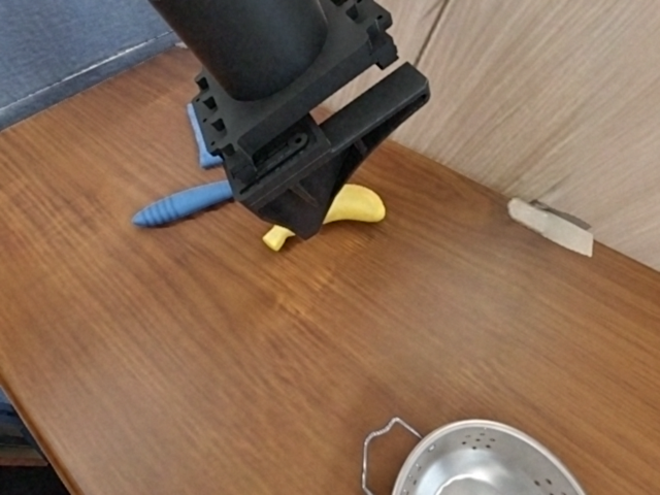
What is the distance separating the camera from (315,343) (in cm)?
22.3

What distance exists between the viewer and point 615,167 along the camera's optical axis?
0.24 meters

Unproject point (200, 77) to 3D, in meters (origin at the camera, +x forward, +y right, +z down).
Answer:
(0.171, -0.068, -0.089)

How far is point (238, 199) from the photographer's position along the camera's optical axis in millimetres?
148

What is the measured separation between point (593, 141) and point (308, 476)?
0.30 metres

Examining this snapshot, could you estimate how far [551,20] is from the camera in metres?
0.21

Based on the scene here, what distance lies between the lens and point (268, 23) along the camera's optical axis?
0.12m

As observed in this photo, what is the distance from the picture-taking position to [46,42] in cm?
36.0

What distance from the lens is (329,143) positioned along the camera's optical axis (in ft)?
0.47

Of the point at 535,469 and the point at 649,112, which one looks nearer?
the point at 535,469

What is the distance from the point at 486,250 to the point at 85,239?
332 mm

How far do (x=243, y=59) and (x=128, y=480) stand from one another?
22.1cm

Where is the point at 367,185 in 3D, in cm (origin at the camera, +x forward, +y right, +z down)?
(31.0, 3.6, -6.0)

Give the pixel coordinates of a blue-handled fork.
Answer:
[193, 200]

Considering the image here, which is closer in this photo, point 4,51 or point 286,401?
point 286,401

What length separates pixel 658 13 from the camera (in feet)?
0.59

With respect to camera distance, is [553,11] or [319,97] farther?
[553,11]

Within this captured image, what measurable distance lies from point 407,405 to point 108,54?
1.718ft
